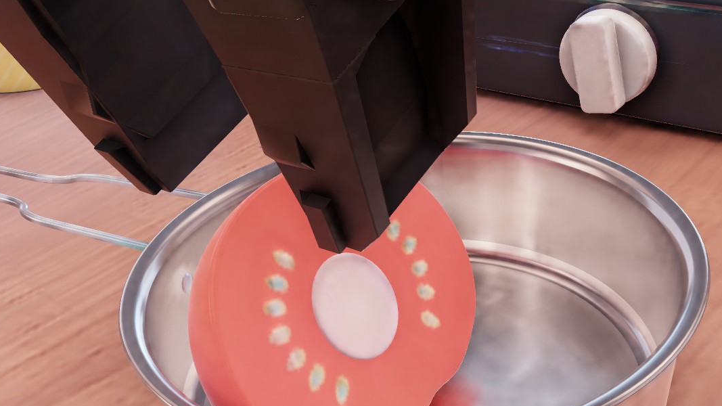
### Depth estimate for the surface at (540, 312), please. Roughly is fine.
0.19 meters.

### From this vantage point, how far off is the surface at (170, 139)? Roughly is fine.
0.12 meters.

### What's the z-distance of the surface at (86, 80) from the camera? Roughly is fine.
0.11 meters.

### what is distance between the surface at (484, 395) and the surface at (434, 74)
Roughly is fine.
0.08 meters.

